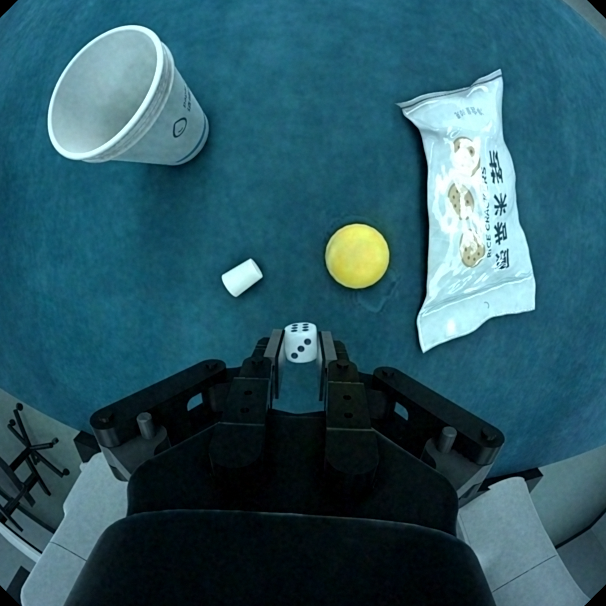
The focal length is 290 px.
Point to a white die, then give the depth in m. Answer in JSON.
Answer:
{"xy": [304, 337], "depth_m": 0.147}

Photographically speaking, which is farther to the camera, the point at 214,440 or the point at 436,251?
the point at 436,251

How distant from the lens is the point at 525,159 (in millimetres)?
179

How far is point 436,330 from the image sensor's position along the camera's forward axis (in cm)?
21.7

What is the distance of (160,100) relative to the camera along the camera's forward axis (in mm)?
96

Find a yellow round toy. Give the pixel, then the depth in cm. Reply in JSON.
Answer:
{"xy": [358, 256], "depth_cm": 18.6}

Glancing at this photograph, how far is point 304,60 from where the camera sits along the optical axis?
0.536 ft

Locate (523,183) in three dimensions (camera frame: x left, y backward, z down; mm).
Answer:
(-196, -185, -105)

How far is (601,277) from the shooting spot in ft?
0.677

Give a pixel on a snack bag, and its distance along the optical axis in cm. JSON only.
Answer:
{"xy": [463, 215], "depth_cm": 17.1}

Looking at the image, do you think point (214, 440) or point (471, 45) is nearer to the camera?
point (214, 440)

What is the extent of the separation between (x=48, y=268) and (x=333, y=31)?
34.4cm

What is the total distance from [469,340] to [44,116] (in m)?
0.483

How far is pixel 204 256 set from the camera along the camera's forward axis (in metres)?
0.208

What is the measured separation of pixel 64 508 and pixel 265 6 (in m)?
0.549

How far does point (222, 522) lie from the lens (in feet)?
0.080

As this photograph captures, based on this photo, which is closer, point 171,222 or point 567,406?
point 171,222

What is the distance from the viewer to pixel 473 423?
0.243 feet

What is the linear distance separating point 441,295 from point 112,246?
0.894 ft

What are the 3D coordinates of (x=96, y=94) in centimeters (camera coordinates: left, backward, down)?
(12.3, -10.6, -12.5)

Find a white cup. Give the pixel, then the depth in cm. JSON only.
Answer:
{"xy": [136, 114], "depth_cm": 8.7}
